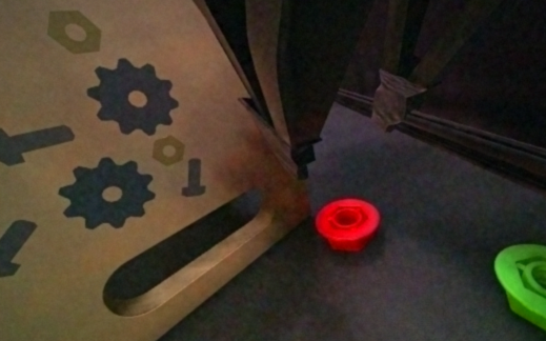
- sensor-to-green nut at column 517, row 272 distance: 2.9 inches.
- depth reading for the red nut at column 358, row 222: 4.8 inches.
- depth to the spot at column 299, row 282: 4.6 inches.
